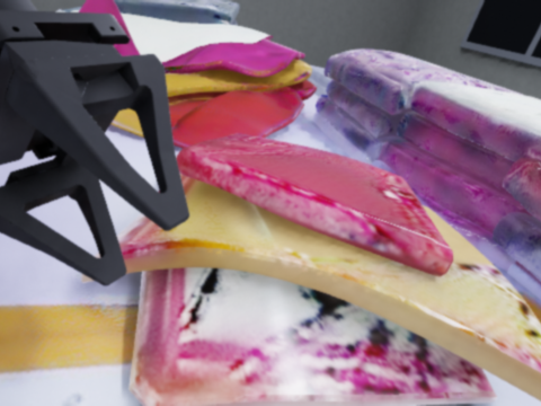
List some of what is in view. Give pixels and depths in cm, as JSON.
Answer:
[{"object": "pinkish-red slab", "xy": [319, 188], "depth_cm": 31.0}]

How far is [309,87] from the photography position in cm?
101.2

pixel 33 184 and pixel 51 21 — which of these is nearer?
pixel 51 21

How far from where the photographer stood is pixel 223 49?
0.84 m

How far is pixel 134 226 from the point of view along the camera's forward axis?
0.32m

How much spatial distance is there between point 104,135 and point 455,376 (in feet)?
0.97

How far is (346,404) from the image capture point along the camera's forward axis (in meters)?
0.26

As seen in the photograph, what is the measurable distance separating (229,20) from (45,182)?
1046 millimetres

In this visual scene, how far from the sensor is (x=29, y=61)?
0.14m

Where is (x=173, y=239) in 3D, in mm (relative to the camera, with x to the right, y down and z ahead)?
(-71, 27, 286)

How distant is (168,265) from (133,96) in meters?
0.14

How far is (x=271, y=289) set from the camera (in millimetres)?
299

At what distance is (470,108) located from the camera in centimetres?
58.4

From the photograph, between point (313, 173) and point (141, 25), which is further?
point (141, 25)

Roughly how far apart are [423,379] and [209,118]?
1.641 ft

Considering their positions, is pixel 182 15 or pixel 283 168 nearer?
pixel 283 168

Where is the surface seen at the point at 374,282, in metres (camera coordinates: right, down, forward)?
(0.071, 0.054, 0.269)

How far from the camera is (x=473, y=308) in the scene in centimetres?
27.6
